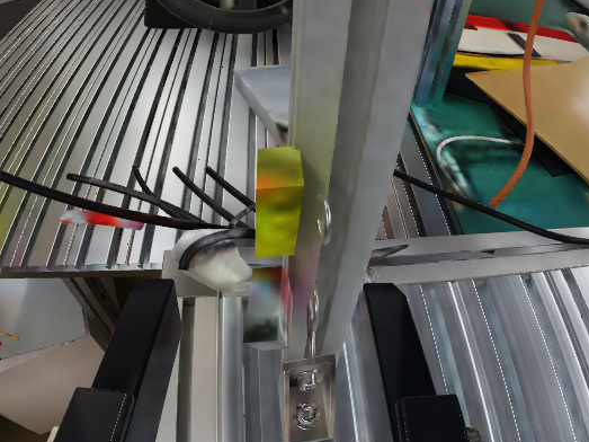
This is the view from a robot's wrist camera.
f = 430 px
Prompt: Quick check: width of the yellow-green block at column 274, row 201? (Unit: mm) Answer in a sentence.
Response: The real-world width of the yellow-green block at column 274, row 201 is close to 11 millimeters.

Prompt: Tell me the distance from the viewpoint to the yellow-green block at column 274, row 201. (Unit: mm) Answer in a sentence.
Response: The range from the camera to the yellow-green block at column 274, row 201 is 107 millimeters.

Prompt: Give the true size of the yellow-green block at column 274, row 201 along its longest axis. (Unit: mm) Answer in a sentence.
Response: The longest visible dimension of the yellow-green block at column 274, row 201 is 32 millimeters.

